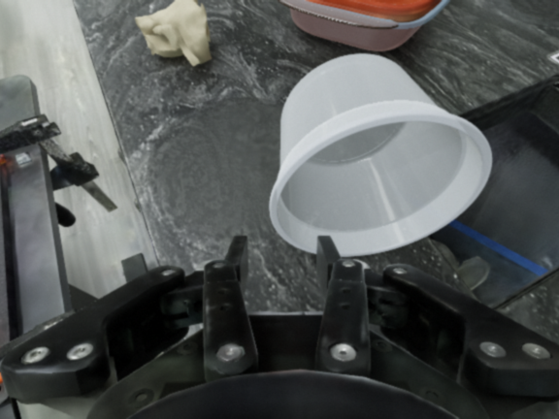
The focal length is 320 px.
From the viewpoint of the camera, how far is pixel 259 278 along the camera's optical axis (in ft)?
0.689

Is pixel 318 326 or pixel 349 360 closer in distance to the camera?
pixel 349 360

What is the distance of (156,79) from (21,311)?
0.266 meters

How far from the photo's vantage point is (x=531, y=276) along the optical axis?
49.3 centimetres

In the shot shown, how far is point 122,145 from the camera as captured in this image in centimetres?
26.4

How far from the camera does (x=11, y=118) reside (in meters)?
0.444

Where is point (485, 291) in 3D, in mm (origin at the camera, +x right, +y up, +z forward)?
(384, -152, 586)

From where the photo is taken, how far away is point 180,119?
0.915 feet

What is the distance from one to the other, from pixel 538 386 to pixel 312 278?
0.143 meters

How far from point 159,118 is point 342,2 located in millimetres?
194

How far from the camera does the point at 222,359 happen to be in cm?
6.8

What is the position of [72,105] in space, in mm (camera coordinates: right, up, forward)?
(-965, 487, 1479)

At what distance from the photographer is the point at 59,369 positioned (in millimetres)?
73

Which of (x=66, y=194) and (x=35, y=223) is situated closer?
(x=35, y=223)

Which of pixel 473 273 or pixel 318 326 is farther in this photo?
pixel 473 273

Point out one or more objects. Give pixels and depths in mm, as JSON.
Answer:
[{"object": "translucent plastic tub", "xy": [388, 149], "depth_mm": 241}, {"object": "crumpled paper", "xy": [189, 38], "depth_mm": 299}, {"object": "food container", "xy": [344, 27], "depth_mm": 310}]

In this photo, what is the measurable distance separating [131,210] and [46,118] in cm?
87.4

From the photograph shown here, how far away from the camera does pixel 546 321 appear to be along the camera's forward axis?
199mm
